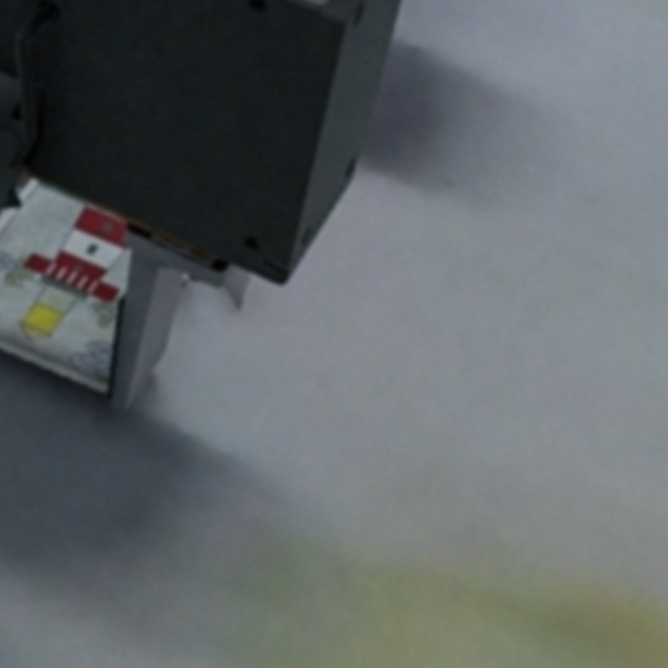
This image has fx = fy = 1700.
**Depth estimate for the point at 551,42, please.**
689 mm

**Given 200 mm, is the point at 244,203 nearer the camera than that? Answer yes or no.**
No

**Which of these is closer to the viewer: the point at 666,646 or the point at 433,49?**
The point at 666,646

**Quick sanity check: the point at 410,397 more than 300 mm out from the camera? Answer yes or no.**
Yes

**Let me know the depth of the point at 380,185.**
590 mm

